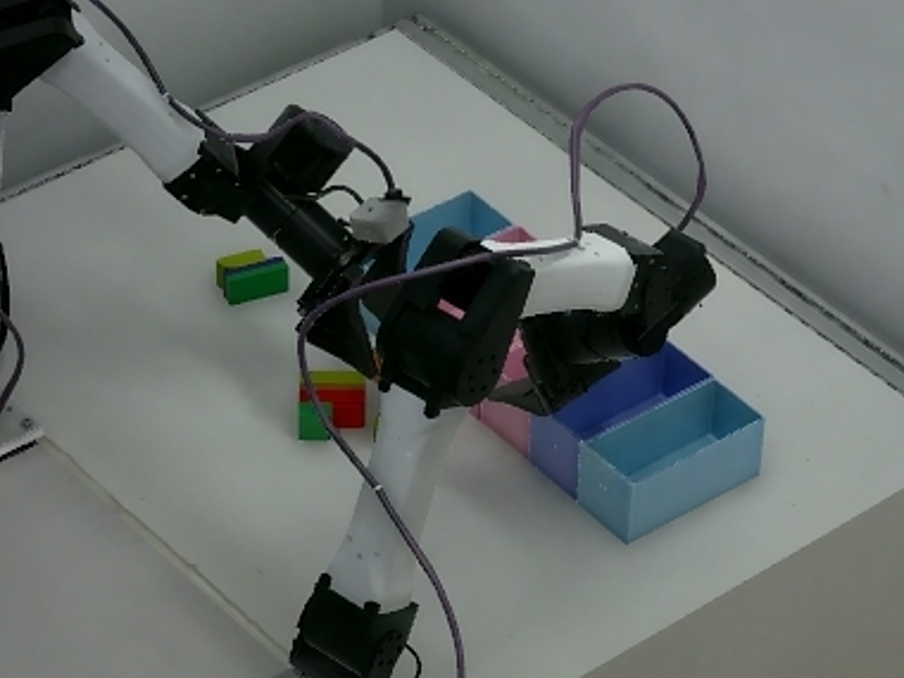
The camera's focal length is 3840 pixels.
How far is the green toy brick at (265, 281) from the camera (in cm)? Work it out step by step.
True size ≈ 6.8 cm
Edges: (226, 291), (290, 275)
Apparent size = √((290 − 226)² + (291 − 275)²) = 66 px
Depth = focal length × true size ÷ apparent size = 3840 × 6.8 ÷ 66 = 395.6 cm
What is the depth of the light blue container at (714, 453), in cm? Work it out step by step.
True size ≈ 19.5 cm
Edges: (578, 506), (762, 414)
Apparent size = √((762 − 578)² + (506 − 414)²) = 206 px
Depth = focal length × true size ÷ apparent size = 3840 × 19.5 ÷ 206 = 363.5 cm
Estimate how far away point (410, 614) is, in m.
3.27
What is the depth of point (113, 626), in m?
3.47
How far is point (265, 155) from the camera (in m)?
3.58
